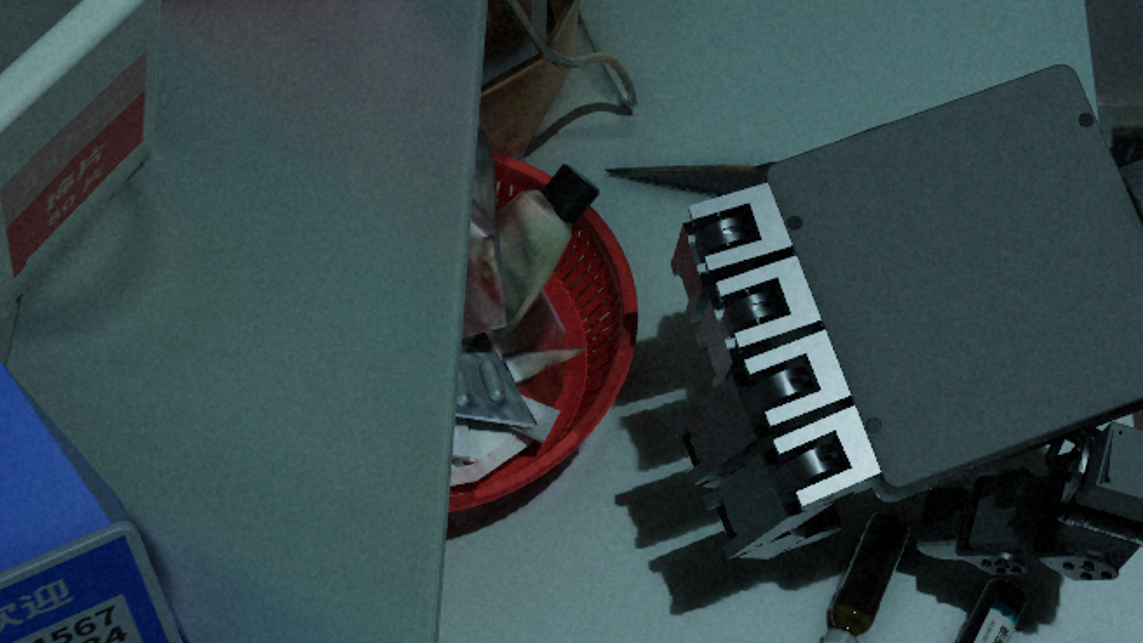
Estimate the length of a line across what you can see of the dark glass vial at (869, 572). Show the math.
Actual span ~ 5.3 cm
Endpoints: (846, 630), (893, 516)
Apparent span = sqrt((893 - 846)**2 + (630 - 516)**2) = 123 px
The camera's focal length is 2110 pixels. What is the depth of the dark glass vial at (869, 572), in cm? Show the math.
Depth = focal length * actual span / apparent span = 2110 * 5.3 / 123 = 90.9 cm
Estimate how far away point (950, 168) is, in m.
0.752
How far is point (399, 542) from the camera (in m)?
0.662
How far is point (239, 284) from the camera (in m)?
0.708
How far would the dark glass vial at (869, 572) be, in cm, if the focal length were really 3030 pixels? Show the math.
Depth = focal length * actual span / apparent span = 3030 * 5.3 / 123 = 130.6 cm
